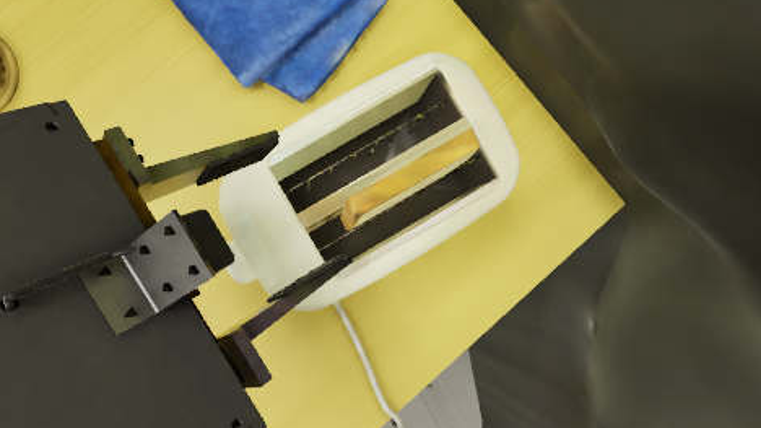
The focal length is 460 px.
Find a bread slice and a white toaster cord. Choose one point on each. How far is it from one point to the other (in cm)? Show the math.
Bread slice: pixel (439, 158), depth ~ 32.2 cm
White toaster cord: pixel (400, 427), depth ~ 50.9 cm
Offset across the image ~ 25.1 cm
Depth offset = 50.9 - 32.2 = 18.7 cm
Straight-line distance = sqrt(offset across the image**2 + depth offset**2) = sqrt(25.1**2 + 18.7**2) = 31.3 cm
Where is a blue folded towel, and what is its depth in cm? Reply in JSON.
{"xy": [285, 4], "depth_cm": 48.1}
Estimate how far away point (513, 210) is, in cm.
52.7
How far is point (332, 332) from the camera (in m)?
0.516
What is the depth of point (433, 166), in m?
0.321
